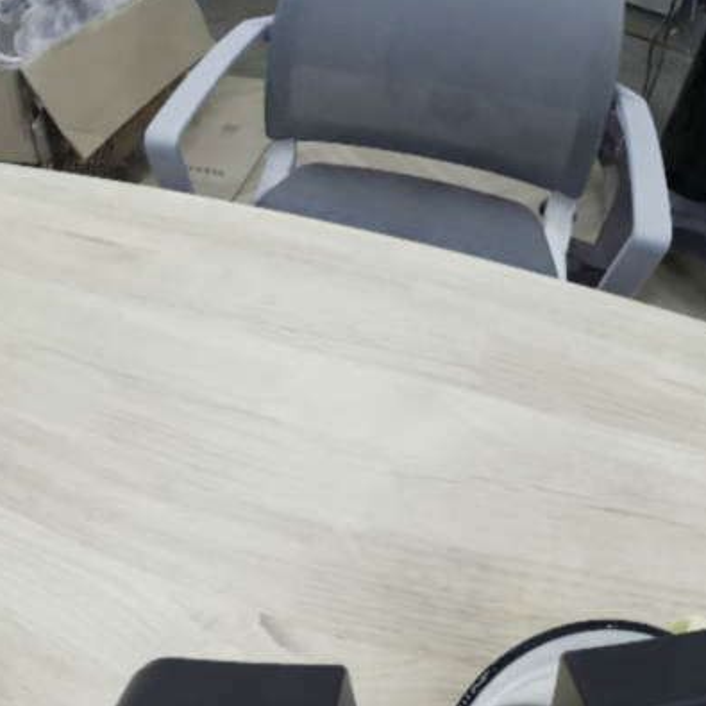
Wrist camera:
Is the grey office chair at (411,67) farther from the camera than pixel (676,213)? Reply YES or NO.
NO.
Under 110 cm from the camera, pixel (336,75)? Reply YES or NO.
YES.
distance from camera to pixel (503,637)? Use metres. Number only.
0.243
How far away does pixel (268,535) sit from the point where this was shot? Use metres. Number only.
0.274
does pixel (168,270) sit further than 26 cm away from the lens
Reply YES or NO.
YES.
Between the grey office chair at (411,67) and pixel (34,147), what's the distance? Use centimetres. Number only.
95.2
